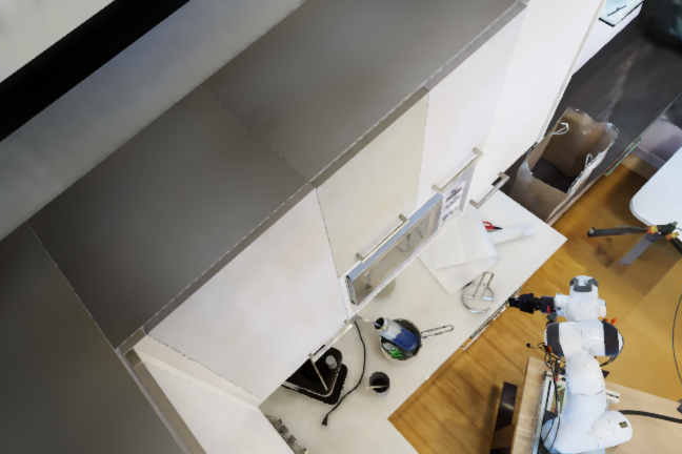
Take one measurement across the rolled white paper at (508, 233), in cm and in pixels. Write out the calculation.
Physical span ≈ 19.0 cm
Endpoints: (490, 238), (532, 228)
Apparent span = √((532 - 490)² + (238 - 228)²) = 43 px
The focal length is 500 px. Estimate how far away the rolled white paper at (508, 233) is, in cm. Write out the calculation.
Distance from the camera = focal length · physical span / apparent span = 500 · 19.0 / 43 = 220.9 cm
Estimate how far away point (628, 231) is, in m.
1.723
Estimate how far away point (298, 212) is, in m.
0.925
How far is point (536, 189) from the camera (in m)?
2.299
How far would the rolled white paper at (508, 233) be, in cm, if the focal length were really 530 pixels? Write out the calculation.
Distance from the camera = focal length · physical span / apparent span = 530 · 19.0 / 43 = 234.2 cm
